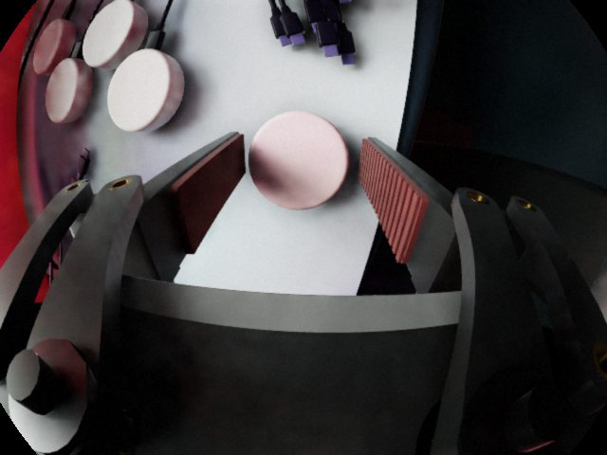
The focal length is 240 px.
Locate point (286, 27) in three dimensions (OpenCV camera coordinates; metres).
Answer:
(-0.008, -0.099, 0.090)

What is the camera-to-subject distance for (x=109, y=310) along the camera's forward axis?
18 millimetres

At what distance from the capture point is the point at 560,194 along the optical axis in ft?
0.56

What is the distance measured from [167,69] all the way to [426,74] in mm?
143

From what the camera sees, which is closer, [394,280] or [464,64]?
[464,64]

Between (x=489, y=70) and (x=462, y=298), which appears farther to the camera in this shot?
(x=489, y=70)

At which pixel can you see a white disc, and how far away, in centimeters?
(118,35), 7.9 centimeters

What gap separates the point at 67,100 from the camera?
0.09m

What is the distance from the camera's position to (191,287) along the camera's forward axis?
2.6cm

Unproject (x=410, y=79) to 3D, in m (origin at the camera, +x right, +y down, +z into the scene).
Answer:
(0.061, -0.085, 0.110)

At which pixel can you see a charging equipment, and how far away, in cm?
(330, 36), 9.0 cm

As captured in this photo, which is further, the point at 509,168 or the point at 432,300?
the point at 509,168

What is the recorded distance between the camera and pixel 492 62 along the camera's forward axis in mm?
620

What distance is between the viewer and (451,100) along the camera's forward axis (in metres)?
0.71

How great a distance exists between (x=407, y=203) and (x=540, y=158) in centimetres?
139.5

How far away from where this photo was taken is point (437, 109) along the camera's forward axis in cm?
73.0

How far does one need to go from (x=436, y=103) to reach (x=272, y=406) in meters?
0.99

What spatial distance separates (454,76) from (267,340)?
1056 mm

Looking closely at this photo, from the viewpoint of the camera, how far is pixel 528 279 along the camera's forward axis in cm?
20.2
